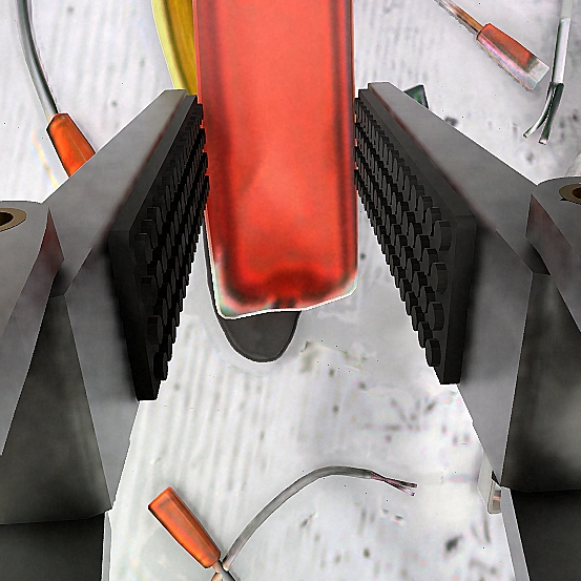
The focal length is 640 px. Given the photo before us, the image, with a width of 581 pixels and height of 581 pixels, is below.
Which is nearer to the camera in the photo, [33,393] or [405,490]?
[33,393]

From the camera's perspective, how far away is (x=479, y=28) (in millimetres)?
203

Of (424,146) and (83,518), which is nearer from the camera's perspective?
(83,518)

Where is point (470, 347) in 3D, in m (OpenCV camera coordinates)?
(0.019, 0.006, 0.066)

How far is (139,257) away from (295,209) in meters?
0.072

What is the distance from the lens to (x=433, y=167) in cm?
7.7

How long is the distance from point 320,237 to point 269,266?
0.013 metres

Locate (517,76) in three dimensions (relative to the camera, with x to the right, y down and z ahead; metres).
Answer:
(0.073, -0.069, 0.203)

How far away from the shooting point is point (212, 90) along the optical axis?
0.127 metres

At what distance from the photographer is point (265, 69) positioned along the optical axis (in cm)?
12.6

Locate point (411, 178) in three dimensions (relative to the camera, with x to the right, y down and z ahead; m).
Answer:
(0.015, -0.014, 0.078)

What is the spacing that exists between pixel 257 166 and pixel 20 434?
3.45 inches

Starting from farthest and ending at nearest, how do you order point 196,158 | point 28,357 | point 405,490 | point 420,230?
point 405,490 → point 196,158 → point 420,230 → point 28,357

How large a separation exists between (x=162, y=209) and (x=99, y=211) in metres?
0.011

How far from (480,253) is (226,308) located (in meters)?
0.084

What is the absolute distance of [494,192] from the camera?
0.066m

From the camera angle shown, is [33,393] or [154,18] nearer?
[33,393]

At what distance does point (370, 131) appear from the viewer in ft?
0.350

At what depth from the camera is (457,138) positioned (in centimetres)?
8.6

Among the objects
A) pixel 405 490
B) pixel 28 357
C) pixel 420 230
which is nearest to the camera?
pixel 28 357

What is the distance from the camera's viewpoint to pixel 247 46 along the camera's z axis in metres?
0.125

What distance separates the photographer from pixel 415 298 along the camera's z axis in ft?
0.266
